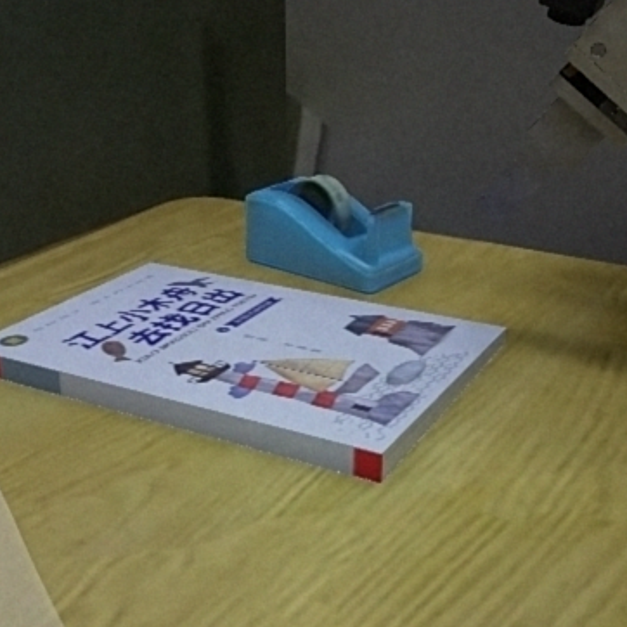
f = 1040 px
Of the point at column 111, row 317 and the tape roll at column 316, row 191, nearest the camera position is the point at column 111, row 317.
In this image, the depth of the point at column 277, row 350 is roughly 0.473 m.
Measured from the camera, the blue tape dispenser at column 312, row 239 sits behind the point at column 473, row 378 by 0.108 m.
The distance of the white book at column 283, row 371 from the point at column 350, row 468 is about 0.074 m.
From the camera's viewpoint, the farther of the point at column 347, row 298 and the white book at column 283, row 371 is the point at column 347, row 298.
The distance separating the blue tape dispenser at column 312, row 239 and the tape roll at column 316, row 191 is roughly 0.031 m.
